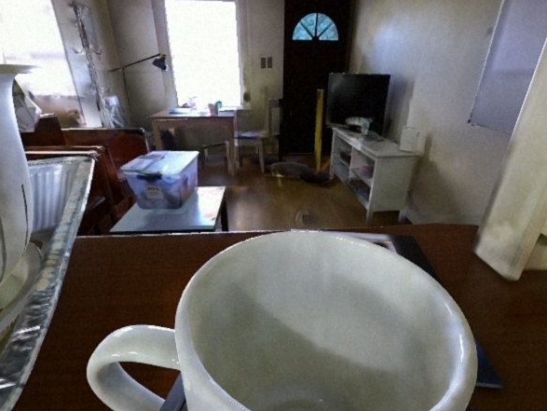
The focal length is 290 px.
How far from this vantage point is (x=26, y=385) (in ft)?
0.539

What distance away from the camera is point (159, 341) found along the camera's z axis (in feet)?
0.316

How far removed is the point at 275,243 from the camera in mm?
121

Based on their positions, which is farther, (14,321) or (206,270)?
(14,321)

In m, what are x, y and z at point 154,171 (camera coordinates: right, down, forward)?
(-0.668, -0.189, 1.615)

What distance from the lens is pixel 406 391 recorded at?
106 mm

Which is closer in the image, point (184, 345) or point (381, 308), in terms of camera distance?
point (184, 345)

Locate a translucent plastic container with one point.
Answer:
(154,181)

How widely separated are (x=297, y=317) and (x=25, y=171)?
7.71 inches

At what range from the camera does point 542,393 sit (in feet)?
0.515

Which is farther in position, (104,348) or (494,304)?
(494,304)

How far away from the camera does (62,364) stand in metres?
0.175

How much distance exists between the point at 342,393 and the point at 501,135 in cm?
197.6

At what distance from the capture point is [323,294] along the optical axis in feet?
0.432

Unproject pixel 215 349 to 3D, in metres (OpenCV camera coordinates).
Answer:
(-0.022, 0.056, 0.111)

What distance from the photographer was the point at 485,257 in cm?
26.0

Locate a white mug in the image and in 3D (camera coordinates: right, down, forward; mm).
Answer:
[293, 386], at (10, 94, 149)

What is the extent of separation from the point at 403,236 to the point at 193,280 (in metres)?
0.264

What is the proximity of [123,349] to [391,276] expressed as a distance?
9.6 centimetres
